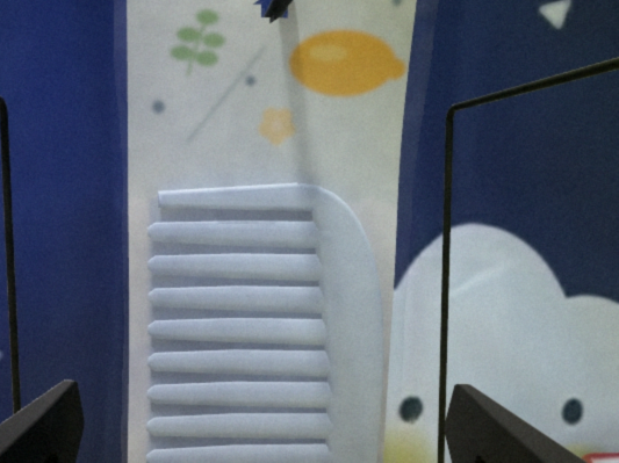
1. How far do the arm's fingertips sit from the black wire rack seen at (506, 93) in centimetres?
about 17.4cm
2. Is the surface at (443, 368) on the left or right of the gripper as seen in the photo?
right
3. How far is the surface at (443, 368) beyond where the jaws currently end, along the gripper axis in centimetres?
about 13.3cm
4. The gripper tips — how far from the surface at (441, 400) in centimetres?
about 20.6cm
5. how much further forward from fingertips to the surface at (9, 217)
Measure in centimetres.
about 13.5cm
6. How far sideways must you move the gripper to be aligned with the surface at (9, 217) in centimetres?
left by 12.3cm
